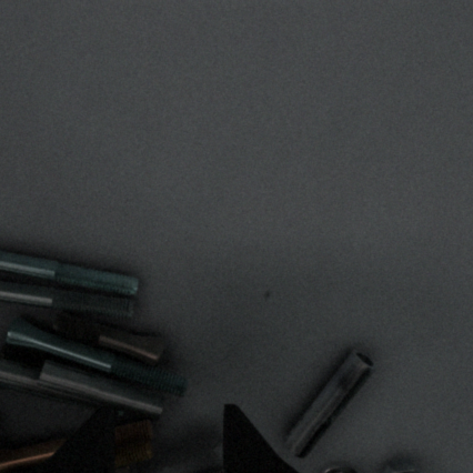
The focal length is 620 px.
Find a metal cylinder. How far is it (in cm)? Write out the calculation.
Pixel: (139, 398)
Opposite edges: (41, 372), (162, 408)
Span in pixels = √((162 − 41)² + (408 − 372)²) = 126 px
True span ≈ 4.4 cm
Distance = focal length × true span / span in pixels = 620 × 4.4 / 126 = 21.7 cm
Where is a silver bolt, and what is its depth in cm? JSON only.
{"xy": [37, 298], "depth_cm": 21.4}
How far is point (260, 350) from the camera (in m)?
0.235
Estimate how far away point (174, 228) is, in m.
0.215
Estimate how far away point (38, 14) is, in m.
0.187
